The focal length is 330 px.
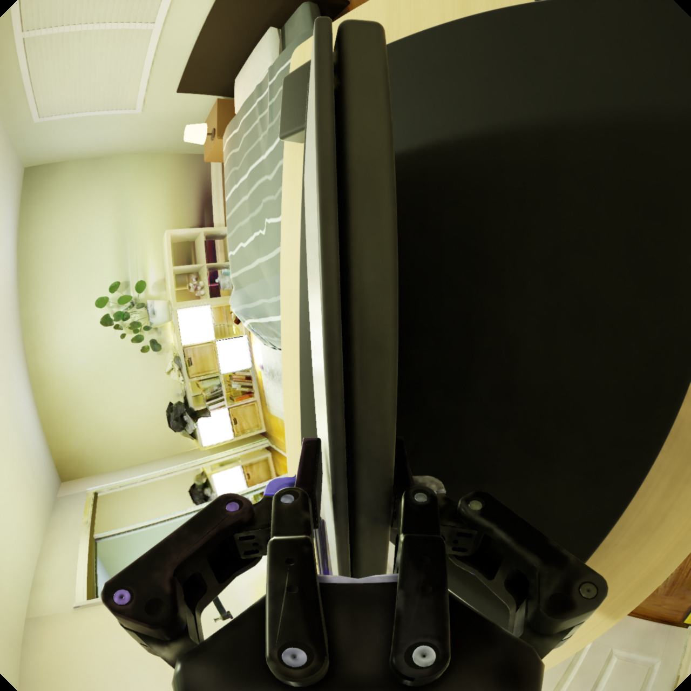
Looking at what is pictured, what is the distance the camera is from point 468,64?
147mm

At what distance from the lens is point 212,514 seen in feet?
0.288

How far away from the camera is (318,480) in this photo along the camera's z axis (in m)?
0.121

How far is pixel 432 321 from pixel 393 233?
0.148 metres

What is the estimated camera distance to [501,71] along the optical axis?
5.24 inches

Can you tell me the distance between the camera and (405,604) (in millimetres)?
56

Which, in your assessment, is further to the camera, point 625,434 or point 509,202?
point 509,202

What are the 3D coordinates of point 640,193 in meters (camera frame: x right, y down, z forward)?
(0.141, -0.073, 0.100)

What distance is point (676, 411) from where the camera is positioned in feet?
0.334

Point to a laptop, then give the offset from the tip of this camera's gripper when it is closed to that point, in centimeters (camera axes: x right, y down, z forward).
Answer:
(345, 335), offset (-0.4, -5.3, -4.6)

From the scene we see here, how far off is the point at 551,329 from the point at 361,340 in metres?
0.127

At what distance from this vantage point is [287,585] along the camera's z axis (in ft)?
0.198

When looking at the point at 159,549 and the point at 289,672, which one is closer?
the point at 289,672

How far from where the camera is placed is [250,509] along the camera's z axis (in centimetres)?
9.3

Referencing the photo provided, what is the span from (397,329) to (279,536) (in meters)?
0.069

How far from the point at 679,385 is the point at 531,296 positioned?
0.098 metres

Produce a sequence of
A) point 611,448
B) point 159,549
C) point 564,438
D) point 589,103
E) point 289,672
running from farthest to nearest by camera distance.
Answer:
point 564,438 > point 611,448 > point 589,103 > point 159,549 > point 289,672

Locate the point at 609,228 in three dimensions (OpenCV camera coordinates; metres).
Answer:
(0.131, -0.058, 0.118)
